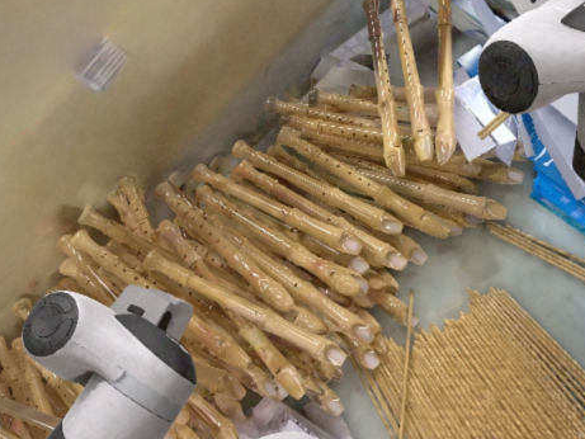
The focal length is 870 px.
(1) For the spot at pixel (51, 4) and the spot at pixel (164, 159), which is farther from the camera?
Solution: spot at pixel (164, 159)
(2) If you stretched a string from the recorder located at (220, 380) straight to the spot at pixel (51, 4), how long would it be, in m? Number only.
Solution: 0.53
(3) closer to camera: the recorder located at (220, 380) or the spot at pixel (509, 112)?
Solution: spot at pixel (509, 112)
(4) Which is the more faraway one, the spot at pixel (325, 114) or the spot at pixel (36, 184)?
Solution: spot at pixel (325, 114)
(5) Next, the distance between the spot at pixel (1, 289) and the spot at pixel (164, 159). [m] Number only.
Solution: 0.33
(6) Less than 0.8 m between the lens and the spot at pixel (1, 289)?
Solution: No.
